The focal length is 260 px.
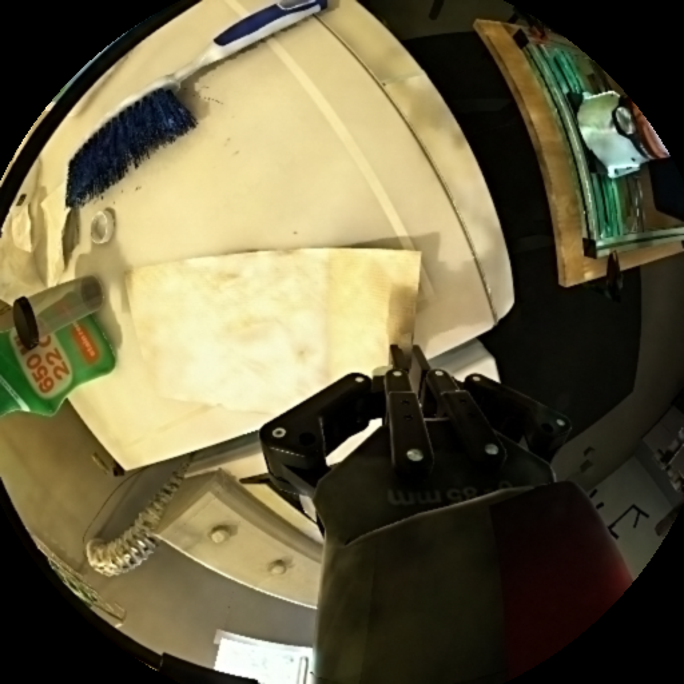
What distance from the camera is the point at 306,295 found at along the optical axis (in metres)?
0.195

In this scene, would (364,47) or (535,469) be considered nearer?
(535,469)

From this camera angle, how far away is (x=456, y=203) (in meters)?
0.160

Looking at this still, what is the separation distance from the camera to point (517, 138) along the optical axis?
81.8 centimetres

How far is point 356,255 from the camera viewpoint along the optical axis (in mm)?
169

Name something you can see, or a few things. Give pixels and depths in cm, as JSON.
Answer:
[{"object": "white paper towel", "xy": [253, 321], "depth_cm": 20.3}, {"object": "appliance panel", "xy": [489, 241], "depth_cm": 16.8}, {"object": "white bottle cap", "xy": [103, 218], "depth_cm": 16.7}, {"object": "small bottle", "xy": [75, 297], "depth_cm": 16.0}]

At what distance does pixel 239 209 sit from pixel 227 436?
0.232m

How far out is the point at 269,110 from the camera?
13.7 cm

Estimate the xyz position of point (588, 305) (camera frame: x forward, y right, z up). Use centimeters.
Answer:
(112.5, 157.9, 23.5)

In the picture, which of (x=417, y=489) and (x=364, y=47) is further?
(x=364, y=47)

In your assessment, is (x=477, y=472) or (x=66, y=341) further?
(x=66, y=341)

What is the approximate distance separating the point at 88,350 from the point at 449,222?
0.379 meters

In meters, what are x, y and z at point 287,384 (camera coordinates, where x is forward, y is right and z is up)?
(0.224, -0.048, -0.037)

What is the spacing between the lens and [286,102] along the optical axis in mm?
135

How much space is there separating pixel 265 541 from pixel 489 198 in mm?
658

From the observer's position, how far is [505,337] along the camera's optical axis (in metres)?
1.253

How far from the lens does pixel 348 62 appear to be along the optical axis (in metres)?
0.116

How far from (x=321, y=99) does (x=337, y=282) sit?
0.146 meters
